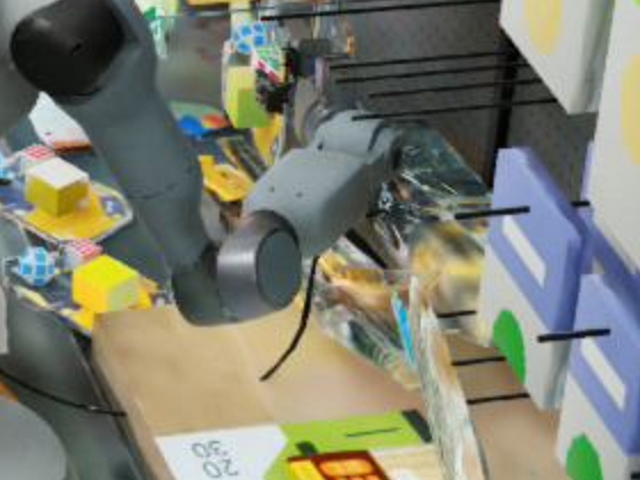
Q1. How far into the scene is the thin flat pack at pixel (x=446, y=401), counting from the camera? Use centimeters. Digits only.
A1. 344

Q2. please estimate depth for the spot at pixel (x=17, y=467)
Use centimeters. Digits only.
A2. 354

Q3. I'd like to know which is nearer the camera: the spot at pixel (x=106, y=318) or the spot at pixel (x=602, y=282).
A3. spot at pixel (x=602, y=282)

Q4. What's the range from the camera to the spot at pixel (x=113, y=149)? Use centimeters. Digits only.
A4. 343

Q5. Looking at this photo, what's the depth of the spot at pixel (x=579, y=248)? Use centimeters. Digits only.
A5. 297

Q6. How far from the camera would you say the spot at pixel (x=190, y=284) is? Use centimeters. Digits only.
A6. 353

